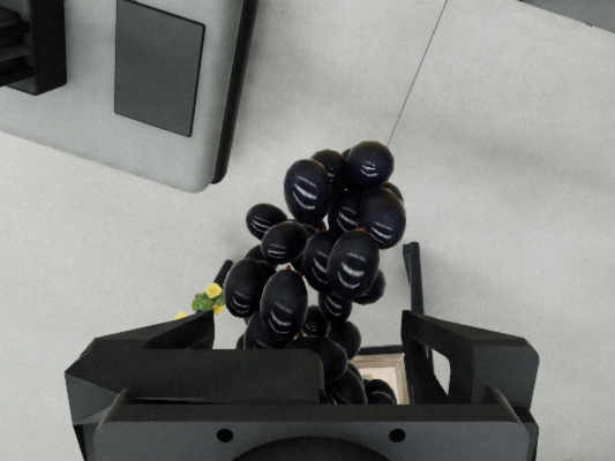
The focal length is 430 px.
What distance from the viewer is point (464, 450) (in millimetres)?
102

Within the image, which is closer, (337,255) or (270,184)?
(337,255)

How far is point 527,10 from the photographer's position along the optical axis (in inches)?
30.75

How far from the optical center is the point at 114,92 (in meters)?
0.774

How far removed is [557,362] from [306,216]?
1.299 meters

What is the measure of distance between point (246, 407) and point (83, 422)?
53mm

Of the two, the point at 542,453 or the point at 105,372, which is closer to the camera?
the point at 105,372

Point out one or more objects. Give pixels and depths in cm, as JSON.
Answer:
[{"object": "black grapes", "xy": [331, 337], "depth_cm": 21.2}]

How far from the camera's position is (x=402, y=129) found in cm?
93.1

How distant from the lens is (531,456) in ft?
0.430

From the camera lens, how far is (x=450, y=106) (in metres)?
0.889

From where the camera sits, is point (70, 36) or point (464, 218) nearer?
point (70, 36)

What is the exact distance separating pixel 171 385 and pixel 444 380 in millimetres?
1340

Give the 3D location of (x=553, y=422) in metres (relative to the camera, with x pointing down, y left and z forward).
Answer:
(0.586, -0.750, 1.323)

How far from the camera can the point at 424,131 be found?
3.037 feet

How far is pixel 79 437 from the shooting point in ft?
0.412

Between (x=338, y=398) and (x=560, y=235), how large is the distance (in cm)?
100.3

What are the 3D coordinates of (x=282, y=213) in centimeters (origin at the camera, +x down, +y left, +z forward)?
(-0.8, 1.2, 20.6)
